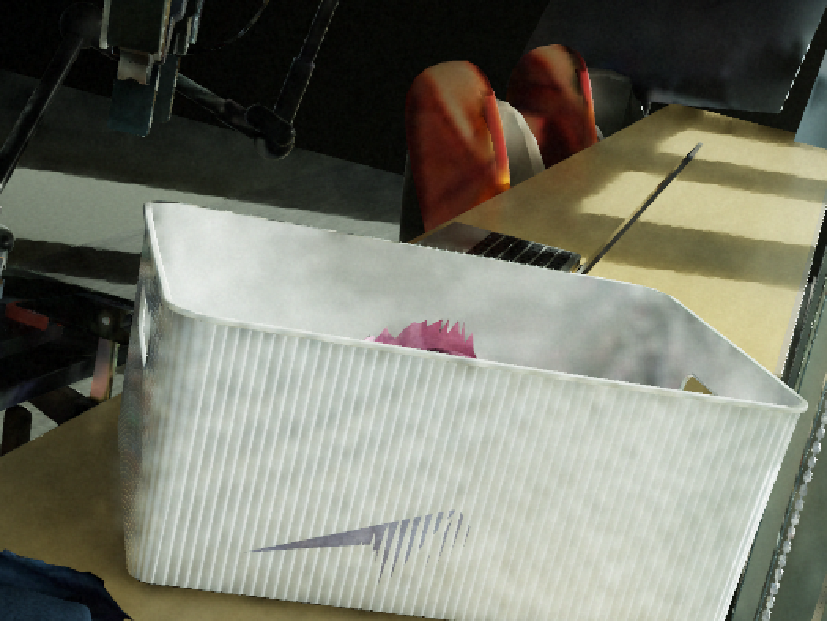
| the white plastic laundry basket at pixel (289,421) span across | 39 centimeters |
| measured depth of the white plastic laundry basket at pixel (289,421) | 95 centimeters |
